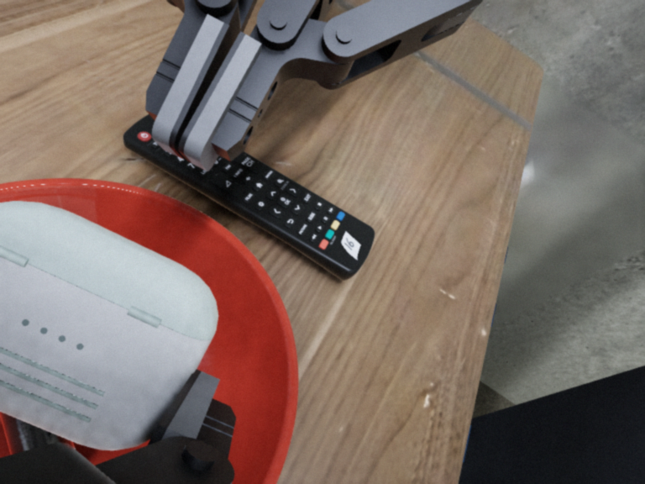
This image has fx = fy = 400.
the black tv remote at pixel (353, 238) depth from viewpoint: 25.9 centimeters
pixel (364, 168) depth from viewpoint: 33.8 centimeters
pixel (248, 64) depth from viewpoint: 11.2 centimeters
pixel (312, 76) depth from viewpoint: 13.0 centimeters
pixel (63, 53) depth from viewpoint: 28.6 centimeters
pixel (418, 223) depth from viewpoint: 32.5 centimeters
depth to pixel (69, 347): 8.5 centimeters
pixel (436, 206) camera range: 34.5 centimeters
